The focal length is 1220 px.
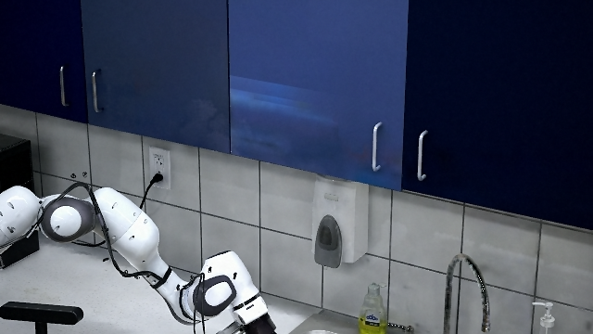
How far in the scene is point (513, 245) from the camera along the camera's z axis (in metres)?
3.019

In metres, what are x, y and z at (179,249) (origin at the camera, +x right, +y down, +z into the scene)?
(-0.346, 0.242, 3.598)

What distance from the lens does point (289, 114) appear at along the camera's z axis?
278.8 cm

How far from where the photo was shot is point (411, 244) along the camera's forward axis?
10.416ft

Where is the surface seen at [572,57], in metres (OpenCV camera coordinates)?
(0.541, -0.214, 2.397)

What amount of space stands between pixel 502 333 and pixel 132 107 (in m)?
1.099

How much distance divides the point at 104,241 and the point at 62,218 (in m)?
0.951

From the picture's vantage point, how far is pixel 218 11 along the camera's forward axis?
2.801 meters

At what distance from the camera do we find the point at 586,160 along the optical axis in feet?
8.039

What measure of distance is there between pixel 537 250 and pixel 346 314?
0.616 metres

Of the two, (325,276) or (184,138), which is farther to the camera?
(325,276)

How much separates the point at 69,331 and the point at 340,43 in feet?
3.853

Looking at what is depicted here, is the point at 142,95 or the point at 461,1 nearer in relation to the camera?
the point at 461,1

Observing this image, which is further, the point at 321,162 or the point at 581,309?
the point at 581,309

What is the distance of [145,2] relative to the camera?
289.9cm

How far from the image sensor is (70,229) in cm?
273.8

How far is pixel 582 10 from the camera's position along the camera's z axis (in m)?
2.356
